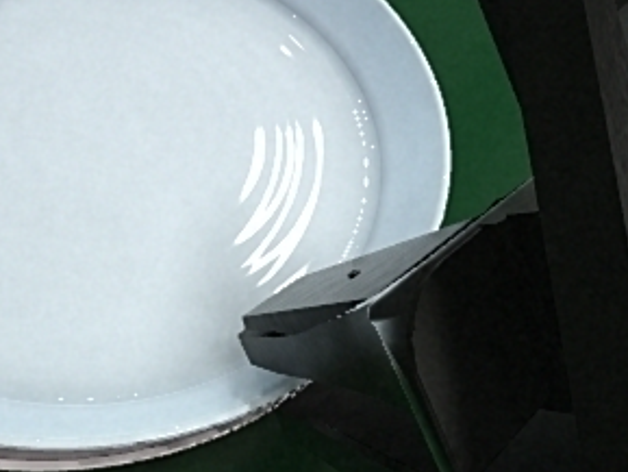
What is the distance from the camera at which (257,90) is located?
0.643ft

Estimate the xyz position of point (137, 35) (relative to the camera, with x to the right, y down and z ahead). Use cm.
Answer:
(-5.4, -6.1, 19.7)

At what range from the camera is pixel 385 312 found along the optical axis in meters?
0.074

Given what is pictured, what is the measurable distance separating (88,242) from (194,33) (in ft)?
0.264

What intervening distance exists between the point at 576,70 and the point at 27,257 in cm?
13.2

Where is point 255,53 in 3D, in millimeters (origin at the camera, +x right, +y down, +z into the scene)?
(-19, -56, 204)

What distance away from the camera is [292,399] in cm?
14.4

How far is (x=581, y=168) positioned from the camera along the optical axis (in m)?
0.055

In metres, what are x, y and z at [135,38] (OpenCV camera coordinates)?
(-0.054, -0.060, 0.197)

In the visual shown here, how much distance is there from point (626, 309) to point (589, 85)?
17 mm

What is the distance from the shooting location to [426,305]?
0.073 metres

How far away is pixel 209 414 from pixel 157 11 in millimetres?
133

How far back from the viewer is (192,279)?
0.159 m

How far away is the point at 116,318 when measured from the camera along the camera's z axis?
149 millimetres

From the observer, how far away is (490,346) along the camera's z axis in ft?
0.256

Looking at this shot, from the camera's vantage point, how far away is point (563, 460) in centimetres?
10.0

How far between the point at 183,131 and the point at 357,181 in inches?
1.94
